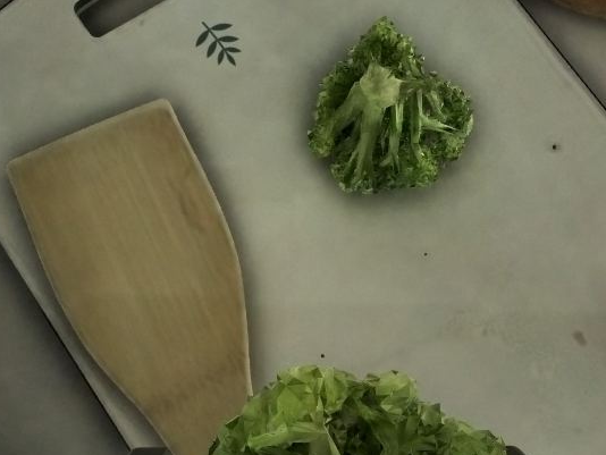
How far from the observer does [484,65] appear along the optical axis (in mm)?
345

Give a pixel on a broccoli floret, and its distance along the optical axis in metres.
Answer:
(362, 104), 0.309 metres

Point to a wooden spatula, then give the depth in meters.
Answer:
(139, 302), 0.308 meters

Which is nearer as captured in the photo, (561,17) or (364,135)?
(364,135)

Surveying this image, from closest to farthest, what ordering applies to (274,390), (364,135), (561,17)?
1. (274,390)
2. (364,135)
3. (561,17)

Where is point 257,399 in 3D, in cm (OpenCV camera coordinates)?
(-0.8, 2.9, 15.0)

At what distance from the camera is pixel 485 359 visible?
0.317 metres

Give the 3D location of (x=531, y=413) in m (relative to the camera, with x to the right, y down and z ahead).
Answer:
(0.079, 0.064, 0.314)

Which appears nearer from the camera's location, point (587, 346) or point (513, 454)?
point (513, 454)

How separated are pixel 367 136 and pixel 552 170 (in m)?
0.075

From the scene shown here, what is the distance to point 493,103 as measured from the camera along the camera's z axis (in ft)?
1.121

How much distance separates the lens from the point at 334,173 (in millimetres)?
324

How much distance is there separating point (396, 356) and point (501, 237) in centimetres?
5.8

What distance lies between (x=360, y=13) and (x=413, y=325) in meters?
0.121

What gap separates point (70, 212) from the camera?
31.3 centimetres

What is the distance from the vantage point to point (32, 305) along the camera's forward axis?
32.1 centimetres

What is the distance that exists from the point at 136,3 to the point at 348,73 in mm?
93

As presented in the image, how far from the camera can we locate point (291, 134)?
1.095 feet

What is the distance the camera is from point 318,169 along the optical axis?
33.1 cm
